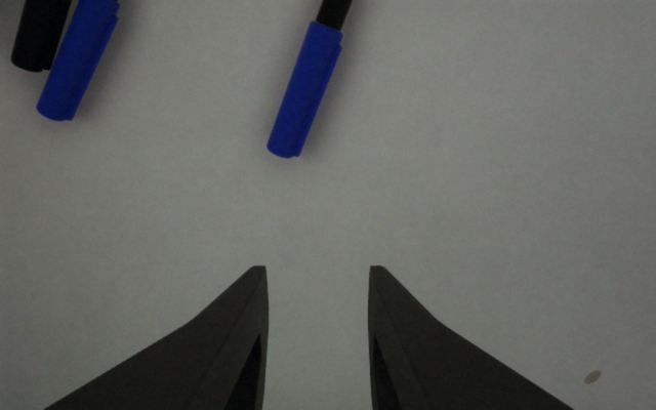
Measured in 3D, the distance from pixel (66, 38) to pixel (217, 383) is 155 millimeters.
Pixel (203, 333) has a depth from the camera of 84 millimeters.
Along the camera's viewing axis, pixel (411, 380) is 73 millimeters out.
